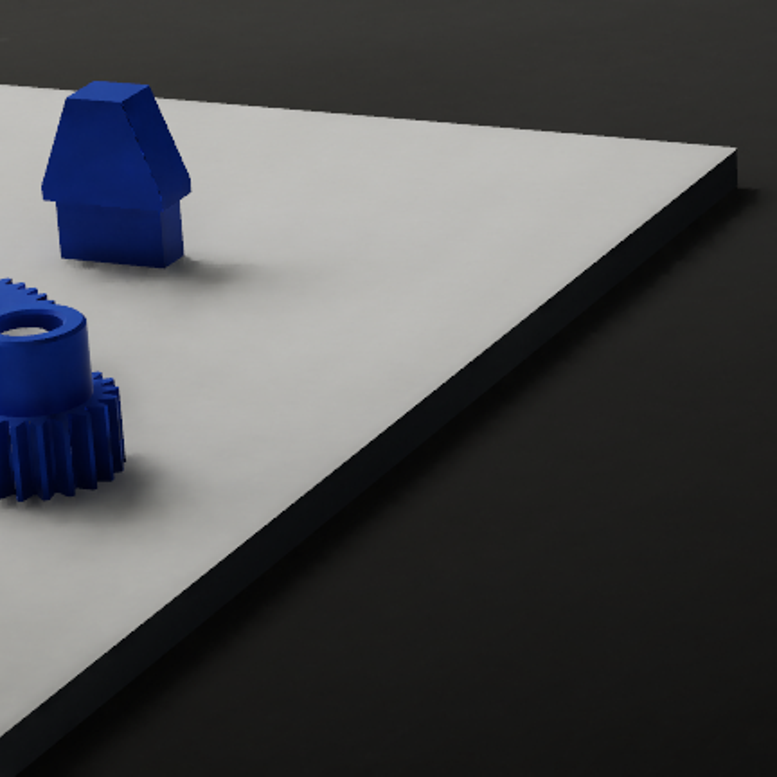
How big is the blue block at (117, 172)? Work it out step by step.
True size ≈ 2.8 cm
Endpoints: (109, 262), (127, 82)
Size in pixels = √((127 - 109)² + (262 - 82)²) = 181 px
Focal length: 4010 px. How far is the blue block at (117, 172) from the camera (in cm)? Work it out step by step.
Distance from the camera = focal length · true size / size in pixels = 4010 · 2.8 / 181 = 62.0 cm
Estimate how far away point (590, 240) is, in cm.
60.4
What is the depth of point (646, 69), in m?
0.707
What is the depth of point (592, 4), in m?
0.749
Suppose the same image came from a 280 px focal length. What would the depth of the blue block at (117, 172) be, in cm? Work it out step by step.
Distance from the camera = focal length · true size / size in pixels = 280 · 2.8 / 181 = 4.3 cm
